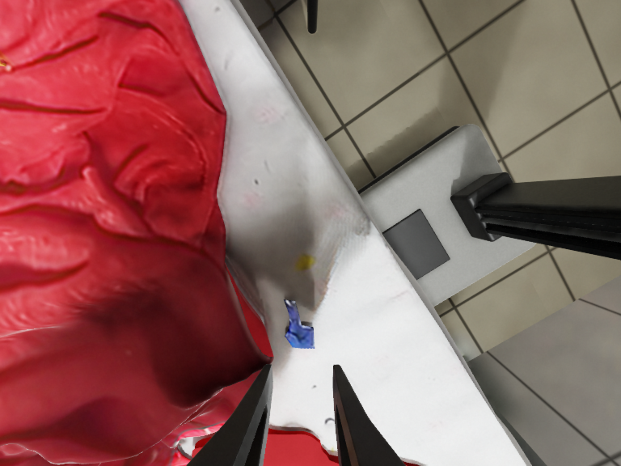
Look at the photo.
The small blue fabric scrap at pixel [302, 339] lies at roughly 13.5 centimetres from the camera.
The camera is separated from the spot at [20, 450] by 9.0 centimetres.
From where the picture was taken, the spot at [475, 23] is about 79.8 centimetres away.
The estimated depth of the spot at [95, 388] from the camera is 9.5 centimetres.
